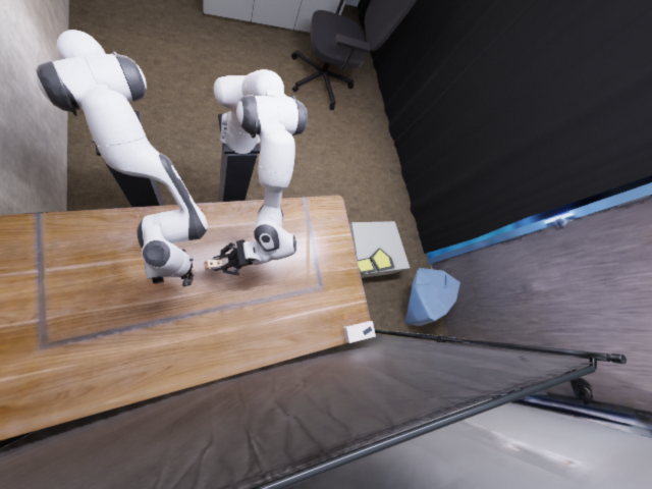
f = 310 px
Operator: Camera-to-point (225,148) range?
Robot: 1.44 m
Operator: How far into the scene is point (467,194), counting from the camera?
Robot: 2.28 m
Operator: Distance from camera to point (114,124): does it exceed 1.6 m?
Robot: nope
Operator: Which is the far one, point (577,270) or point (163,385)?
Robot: point (577,270)
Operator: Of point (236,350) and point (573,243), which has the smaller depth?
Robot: point (236,350)
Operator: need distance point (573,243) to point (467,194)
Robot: 0.75 m
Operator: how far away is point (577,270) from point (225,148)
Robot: 1.99 m
